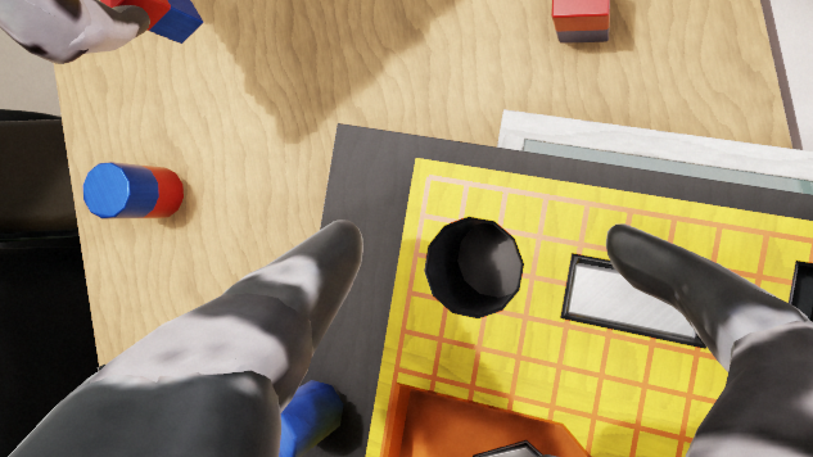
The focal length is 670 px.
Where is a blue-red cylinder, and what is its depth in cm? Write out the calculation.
Position in the image: (148, 186)
Endpoints: (83, 190), (183, 190)
Apparent span = 183 - 83 = 100 px
Actual span: about 3.6 cm
Depth = focal length * actual span / apparent span = 670 * 3.6 / 100 = 24.1 cm
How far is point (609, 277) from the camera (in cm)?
14.8
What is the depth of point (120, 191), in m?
0.24
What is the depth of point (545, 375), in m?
0.15
